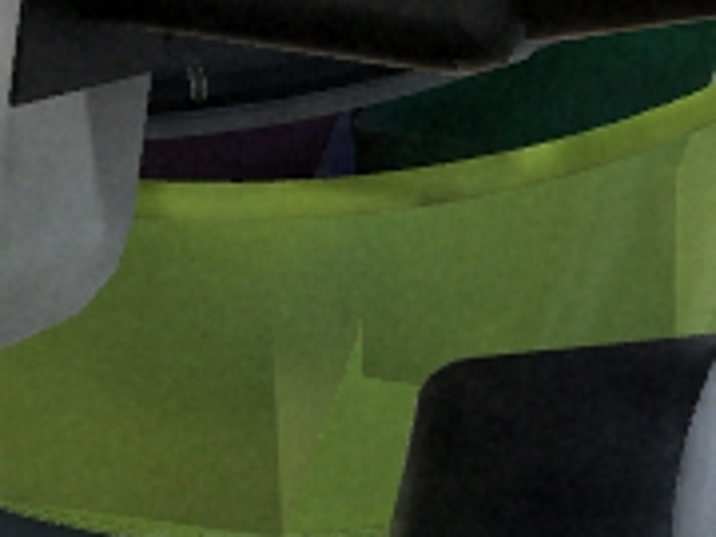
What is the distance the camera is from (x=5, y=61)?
0.19 m

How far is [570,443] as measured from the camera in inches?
14.84

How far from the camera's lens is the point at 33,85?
0.624ft

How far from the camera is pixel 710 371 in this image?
37.9 centimetres

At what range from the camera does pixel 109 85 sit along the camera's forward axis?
0.657 ft
